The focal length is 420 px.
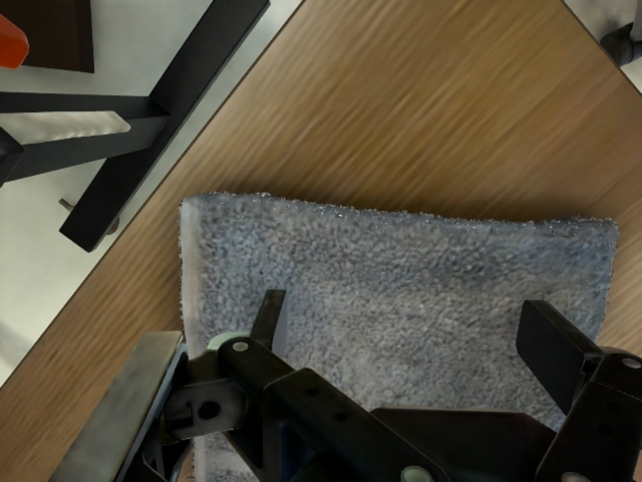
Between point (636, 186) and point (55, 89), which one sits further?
point (55, 89)

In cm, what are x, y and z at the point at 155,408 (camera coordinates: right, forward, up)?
(-3.4, 8.6, -3.4)

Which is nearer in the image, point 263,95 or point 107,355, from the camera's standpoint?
point 263,95

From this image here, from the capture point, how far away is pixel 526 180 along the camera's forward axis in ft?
0.56

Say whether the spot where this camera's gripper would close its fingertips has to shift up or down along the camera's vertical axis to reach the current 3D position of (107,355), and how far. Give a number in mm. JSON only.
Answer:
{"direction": "down", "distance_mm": 30}

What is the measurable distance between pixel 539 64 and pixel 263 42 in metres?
0.74

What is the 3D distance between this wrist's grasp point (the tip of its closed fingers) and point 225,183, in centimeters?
8.6

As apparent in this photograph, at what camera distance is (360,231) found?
0.16 meters

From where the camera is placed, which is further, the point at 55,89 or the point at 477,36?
the point at 55,89

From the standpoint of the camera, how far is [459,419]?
0.293 feet

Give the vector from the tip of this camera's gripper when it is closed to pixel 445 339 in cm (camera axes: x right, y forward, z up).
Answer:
(2.2, 1.0, -1.6)

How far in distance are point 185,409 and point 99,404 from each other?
0.03m

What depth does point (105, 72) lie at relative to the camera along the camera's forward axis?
0.83 m

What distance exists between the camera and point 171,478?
0.10 metres

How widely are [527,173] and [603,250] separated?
0.133 ft

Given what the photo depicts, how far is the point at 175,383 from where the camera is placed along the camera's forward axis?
98 mm

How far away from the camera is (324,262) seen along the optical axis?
0.540 ft

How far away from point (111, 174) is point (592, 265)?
31.37 inches

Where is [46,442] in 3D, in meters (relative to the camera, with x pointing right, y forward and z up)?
(-0.144, 0.220, -0.105)

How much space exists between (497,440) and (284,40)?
0.14 meters

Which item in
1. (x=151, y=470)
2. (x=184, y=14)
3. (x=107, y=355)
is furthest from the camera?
(x=184, y=14)

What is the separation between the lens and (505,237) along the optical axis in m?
0.16

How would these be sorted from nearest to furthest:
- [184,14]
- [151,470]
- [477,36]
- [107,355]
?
[151,470] → [477,36] → [107,355] → [184,14]

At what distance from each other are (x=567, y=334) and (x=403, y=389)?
0.08 meters

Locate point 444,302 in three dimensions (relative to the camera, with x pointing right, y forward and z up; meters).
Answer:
(0.051, 0.171, -0.025)

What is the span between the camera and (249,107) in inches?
6.52

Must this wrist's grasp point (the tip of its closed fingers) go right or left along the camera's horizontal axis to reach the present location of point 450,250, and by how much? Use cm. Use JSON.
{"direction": "right", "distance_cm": 1.9}
